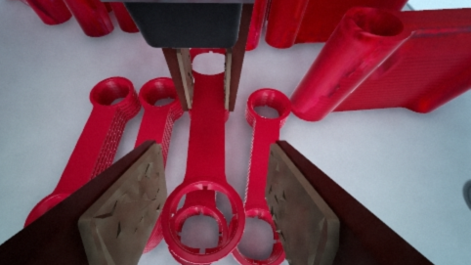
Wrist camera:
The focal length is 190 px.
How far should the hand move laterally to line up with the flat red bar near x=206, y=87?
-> 8 millimetres left
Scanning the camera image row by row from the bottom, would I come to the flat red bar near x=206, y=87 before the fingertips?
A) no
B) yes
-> A)
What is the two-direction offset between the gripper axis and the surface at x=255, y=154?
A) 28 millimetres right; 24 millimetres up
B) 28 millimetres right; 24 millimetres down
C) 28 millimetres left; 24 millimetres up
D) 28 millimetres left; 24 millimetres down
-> B)
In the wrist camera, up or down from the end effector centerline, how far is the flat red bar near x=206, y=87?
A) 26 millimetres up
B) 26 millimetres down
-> A)
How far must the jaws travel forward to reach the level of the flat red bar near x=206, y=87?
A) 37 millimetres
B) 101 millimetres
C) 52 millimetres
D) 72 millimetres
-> D)
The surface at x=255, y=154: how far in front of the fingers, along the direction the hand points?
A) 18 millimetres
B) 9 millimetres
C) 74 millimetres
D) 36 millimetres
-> C)
